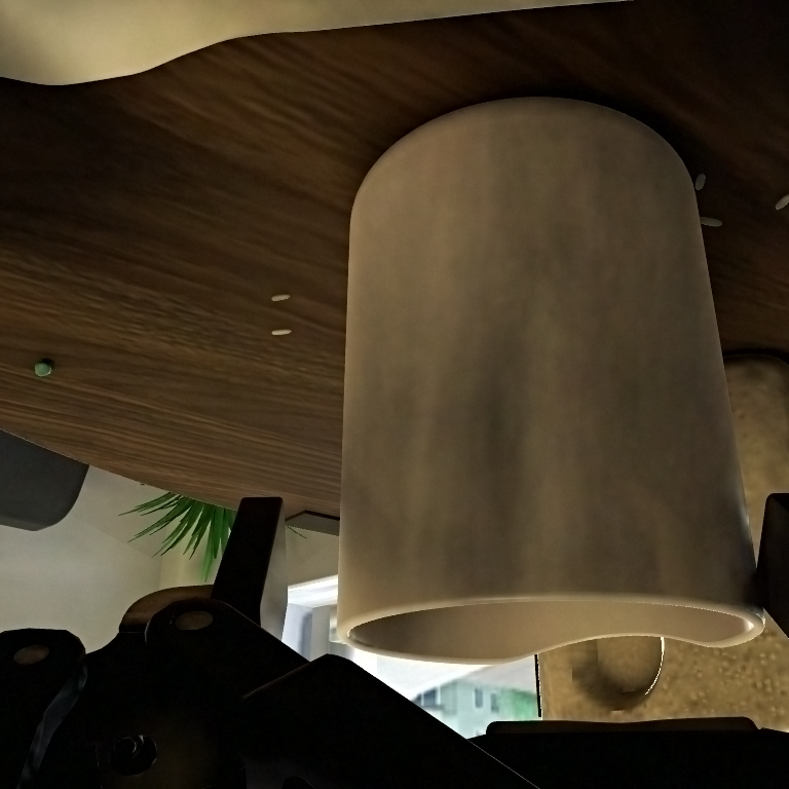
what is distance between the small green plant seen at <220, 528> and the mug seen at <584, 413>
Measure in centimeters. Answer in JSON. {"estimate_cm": 132.9}
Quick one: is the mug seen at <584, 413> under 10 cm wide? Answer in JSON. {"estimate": true}
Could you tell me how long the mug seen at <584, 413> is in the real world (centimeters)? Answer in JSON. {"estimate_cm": 12.2}
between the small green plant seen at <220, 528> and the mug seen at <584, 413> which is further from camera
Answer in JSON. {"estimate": "small green plant"}
